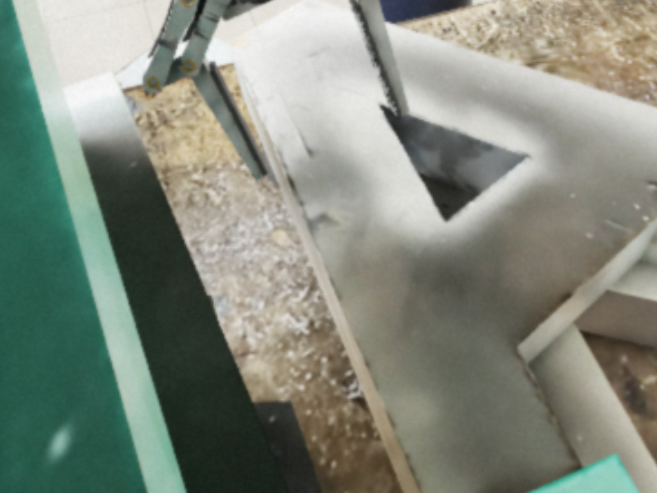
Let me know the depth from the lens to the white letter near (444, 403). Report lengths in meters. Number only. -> 0.342
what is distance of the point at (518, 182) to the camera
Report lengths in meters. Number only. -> 0.412
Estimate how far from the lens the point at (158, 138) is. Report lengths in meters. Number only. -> 0.583
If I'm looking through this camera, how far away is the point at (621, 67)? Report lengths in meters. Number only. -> 0.602
